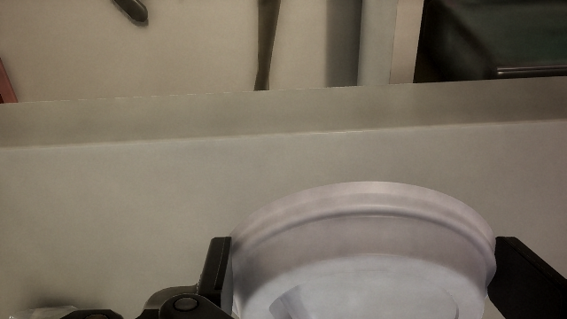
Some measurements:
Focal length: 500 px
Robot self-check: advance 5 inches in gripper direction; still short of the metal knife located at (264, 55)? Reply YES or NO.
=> YES
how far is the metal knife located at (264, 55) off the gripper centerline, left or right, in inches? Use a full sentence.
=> Measured sideways from the fingers, the position of the metal knife located at (264, 55) is 1.3 inches left.
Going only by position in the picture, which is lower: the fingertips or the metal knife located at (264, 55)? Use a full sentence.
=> In the picture, the fingertips appear lower than the metal knife located at (264, 55).
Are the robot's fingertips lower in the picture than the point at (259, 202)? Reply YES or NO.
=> YES.
